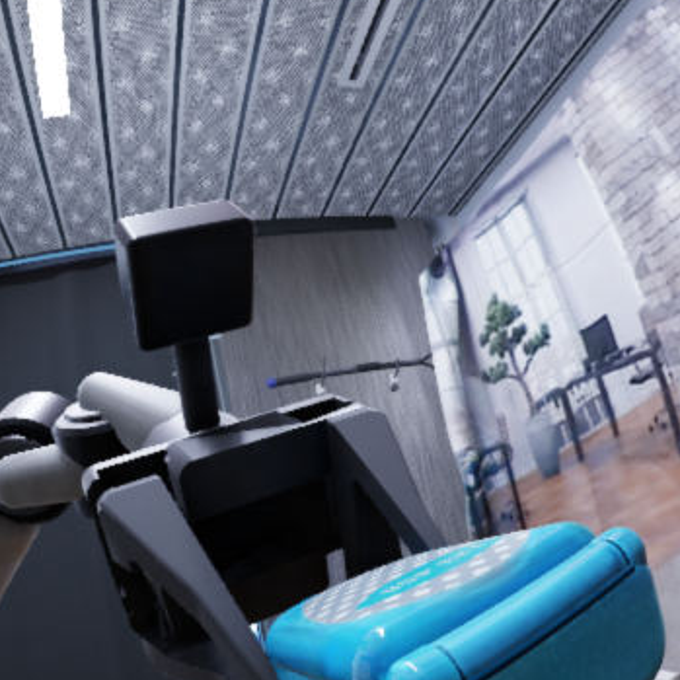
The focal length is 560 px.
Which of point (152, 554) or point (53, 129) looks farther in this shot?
point (53, 129)

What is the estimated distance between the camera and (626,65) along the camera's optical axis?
2.084 ft

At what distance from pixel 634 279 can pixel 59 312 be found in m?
1.715

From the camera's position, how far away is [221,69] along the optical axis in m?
1.389

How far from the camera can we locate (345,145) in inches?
72.85

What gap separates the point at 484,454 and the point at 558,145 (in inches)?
21.94

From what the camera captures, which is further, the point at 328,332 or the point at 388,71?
the point at 328,332

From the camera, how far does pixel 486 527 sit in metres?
1.003

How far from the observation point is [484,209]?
0.982m

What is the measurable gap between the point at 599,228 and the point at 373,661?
0.800 meters

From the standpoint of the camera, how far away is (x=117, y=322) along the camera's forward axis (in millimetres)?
1819

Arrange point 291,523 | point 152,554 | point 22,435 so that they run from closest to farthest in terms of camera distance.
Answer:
1. point 152,554
2. point 291,523
3. point 22,435

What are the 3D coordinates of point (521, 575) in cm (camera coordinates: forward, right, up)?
(7.8, 2.9, -3.4)

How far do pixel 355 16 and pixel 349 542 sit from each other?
1.472 meters

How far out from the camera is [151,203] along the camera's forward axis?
1.854 metres

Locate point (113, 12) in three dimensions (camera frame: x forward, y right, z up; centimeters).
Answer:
(110.3, -47.6, 79.5)

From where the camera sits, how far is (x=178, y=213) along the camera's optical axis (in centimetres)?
17.1
